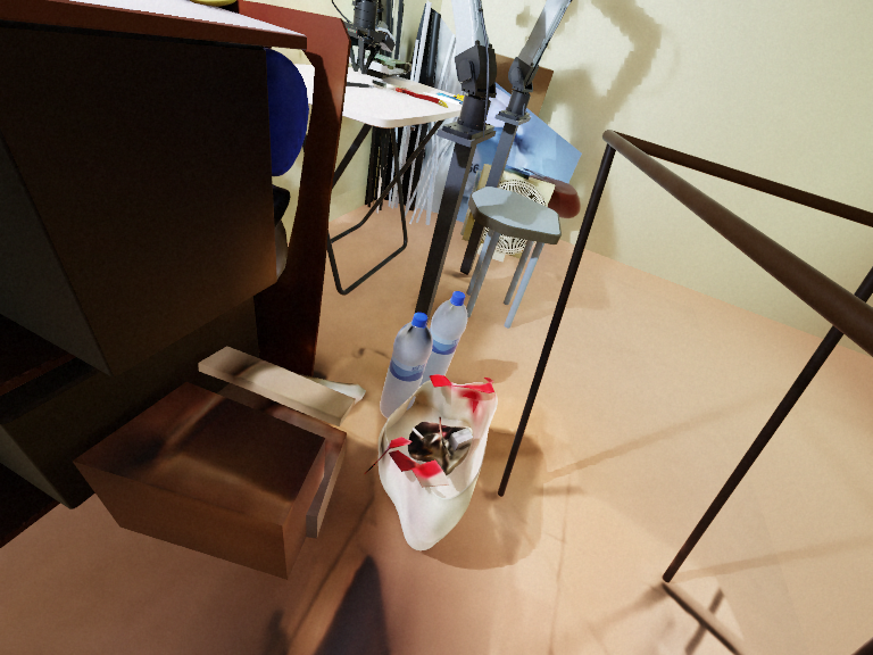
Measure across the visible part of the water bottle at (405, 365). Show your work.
Physical size ≈ 8.0 cm
Edges: (390, 360), (423, 371)
Apparent size = √((423 - 390)² + (371 - 360)²) = 35 px
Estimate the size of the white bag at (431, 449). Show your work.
Physical size ≈ 30.1 cm
Edges: (402, 526), (457, 384)
Apparent size = √((457 - 402)² + (526 - 384)²) = 152 px
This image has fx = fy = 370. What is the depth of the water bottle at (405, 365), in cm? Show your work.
Depth = focal length × physical size / apparent size = 370 × 8.0 / 35 = 84.6 cm
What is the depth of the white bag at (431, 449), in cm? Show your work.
Depth = focal length × physical size / apparent size = 370 × 30.1 / 152 = 73.3 cm
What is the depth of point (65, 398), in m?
0.502
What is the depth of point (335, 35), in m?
0.549
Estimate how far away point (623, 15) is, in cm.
160.5
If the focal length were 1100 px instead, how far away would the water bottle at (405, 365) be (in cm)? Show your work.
Depth = focal length × physical size / apparent size = 1100 × 8.0 / 35 = 251.4 cm
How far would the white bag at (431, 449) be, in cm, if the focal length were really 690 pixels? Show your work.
Depth = focal length × physical size / apparent size = 690 × 30.1 / 152 = 136.6 cm
